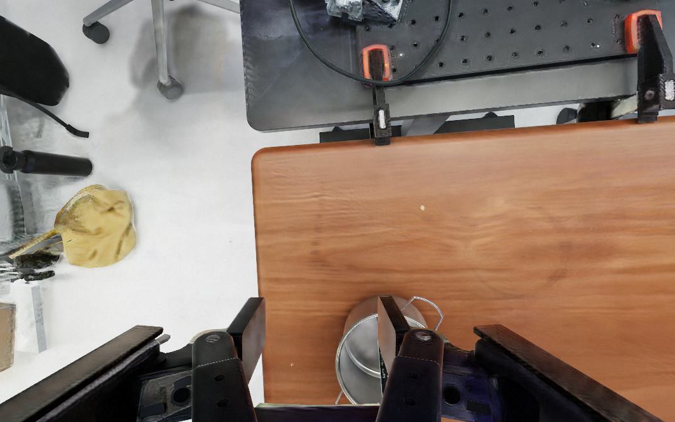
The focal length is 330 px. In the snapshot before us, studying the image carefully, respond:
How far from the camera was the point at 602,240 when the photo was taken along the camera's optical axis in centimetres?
34.2

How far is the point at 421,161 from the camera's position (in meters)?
0.356

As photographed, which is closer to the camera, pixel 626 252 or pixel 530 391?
pixel 530 391

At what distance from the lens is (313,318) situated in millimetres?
377

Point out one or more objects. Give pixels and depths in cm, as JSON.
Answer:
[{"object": "black flask", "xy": [58, 166], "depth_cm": 111.6}, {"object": "black backpack", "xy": [18, 63], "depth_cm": 103.5}, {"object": "yellow bag", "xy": [100, 243], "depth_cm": 114.1}]

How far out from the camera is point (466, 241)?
356mm

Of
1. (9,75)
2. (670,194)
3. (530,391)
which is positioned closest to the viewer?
(530,391)

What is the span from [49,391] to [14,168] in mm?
1328

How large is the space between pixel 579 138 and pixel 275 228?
0.334 m

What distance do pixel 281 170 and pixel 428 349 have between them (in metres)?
0.301

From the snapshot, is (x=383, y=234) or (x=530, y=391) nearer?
(x=530, y=391)

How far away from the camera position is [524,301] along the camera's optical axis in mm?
353

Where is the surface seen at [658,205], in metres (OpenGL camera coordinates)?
(0.319, 0.006, -0.335)

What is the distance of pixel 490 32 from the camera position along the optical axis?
34.9 centimetres

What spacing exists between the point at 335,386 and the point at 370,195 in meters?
0.216

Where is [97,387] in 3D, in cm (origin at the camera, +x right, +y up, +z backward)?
(-5.8, -4.2, -8.0)

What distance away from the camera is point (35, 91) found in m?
1.101

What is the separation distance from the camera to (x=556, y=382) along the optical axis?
7.8 cm
